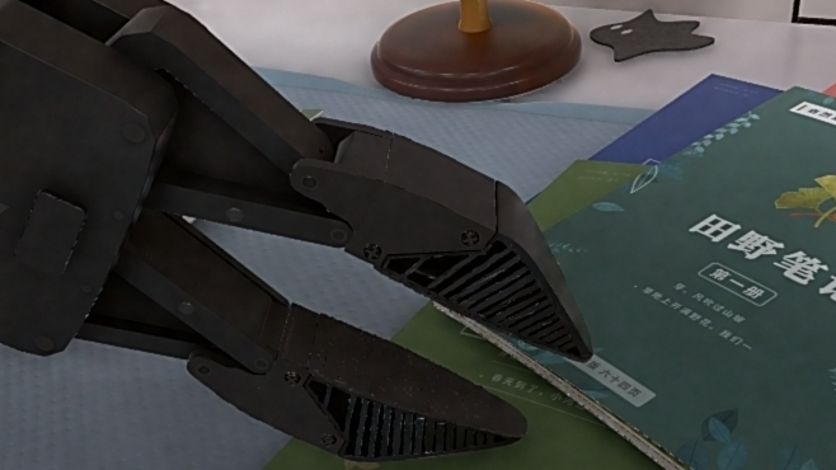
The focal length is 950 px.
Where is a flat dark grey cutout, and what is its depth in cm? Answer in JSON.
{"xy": [618, 38], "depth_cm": 63.9}
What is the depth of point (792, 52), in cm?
60.8
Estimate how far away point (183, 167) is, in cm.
23.3
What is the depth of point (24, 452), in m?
0.348
